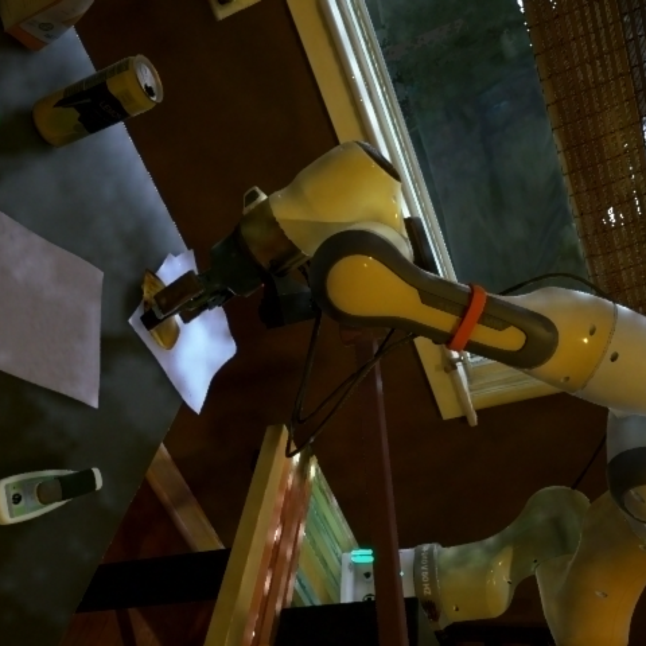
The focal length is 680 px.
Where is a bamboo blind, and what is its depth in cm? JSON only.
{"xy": [608, 109], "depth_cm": 137.1}
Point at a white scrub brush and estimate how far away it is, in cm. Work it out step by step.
Position in the image: (15, 490)
Edges: (33, 472), (42, 513)
Span in the image = √((42 - 33)² + (513 - 472)²) = 42 px
Physical span ≈ 3.7 cm
Distance = focal length × physical span / span in the image = 680 × 3.7 / 42 = 59.9 cm
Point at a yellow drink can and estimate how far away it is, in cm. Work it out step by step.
Position in the image: (96, 97)
Edges: (35, 131), (157, 74)
Span in the image = √((157 - 35)² + (131 - 74)²) = 135 px
Physical span ≈ 15.0 cm
Distance = focal length × physical span / span in the image = 680 × 15.0 / 135 = 75.6 cm
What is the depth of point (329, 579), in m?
1.095
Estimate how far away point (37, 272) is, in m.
0.706
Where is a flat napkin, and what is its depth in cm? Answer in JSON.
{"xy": [19, 333], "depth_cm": 66.1}
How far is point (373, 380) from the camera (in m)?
0.822
